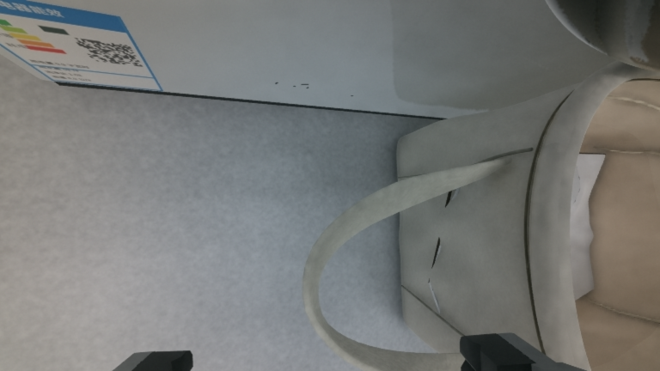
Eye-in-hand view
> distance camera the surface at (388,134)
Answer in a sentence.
The surface at (388,134) sits 0.327 m from the camera.
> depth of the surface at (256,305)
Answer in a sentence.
The z-distance from the camera to the surface at (256,305) is 0.263 m.
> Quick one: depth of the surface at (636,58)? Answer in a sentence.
The surface at (636,58) is at a depth of 0.116 m.
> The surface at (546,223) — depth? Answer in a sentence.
The picture puts the surface at (546,223) at a depth of 0.123 m.
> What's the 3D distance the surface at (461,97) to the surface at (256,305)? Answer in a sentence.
Between the surface at (461,97) and the surface at (256,305), the distance is 0.284 m.
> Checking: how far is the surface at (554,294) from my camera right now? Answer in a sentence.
The z-distance from the camera to the surface at (554,294) is 0.119 m.
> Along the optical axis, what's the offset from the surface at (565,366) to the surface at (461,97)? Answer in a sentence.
Along the optical axis, the surface at (461,97) is offset behind the surface at (565,366) by 0.197 m.
